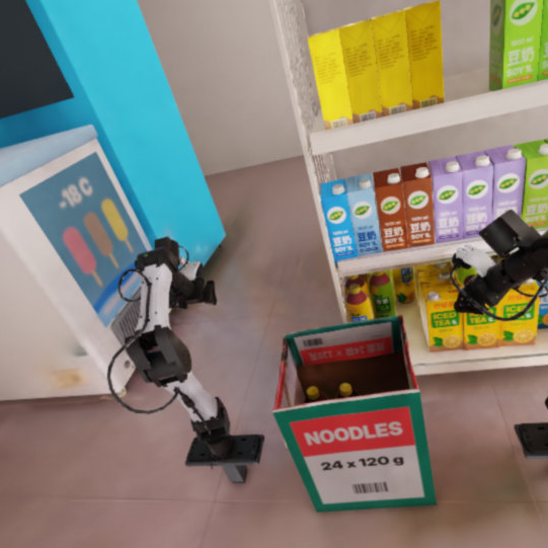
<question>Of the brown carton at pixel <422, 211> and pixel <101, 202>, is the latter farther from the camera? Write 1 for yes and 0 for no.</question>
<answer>1</answer>
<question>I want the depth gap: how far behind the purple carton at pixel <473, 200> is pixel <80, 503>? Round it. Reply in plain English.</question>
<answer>Relative to the camera, pixel <80, 503> is deeper than the purple carton at pixel <473, 200> by 13 inches.</answer>
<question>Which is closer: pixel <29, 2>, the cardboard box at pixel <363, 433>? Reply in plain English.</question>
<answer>Of the cardboard box at pixel <363, 433> and pixel <29, 2>, the one nearer the lens is the cardboard box at pixel <363, 433>.</answer>
